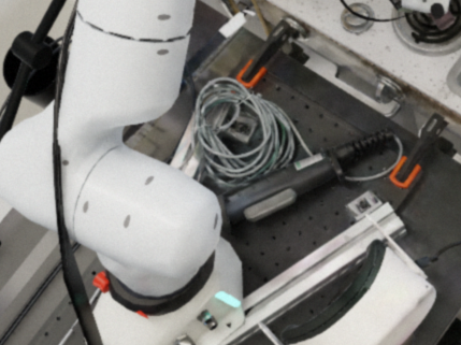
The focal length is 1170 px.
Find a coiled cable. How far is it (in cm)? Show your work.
Pixel: (257, 101)
Opposite edges: (199, 143), (278, 110)
Span in the image = √((278 − 199)² + (143 − 110)²) = 86 px
True span ≈ 11.9 cm
Depth = focal length × true span ÷ span in the image = 1170 × 11.9 ÷ 86 = 161.9 cm
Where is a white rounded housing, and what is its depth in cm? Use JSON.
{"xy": [363, 335], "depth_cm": 132.2}
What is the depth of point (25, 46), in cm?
155.0
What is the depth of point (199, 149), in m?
1.571
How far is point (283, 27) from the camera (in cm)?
162.5
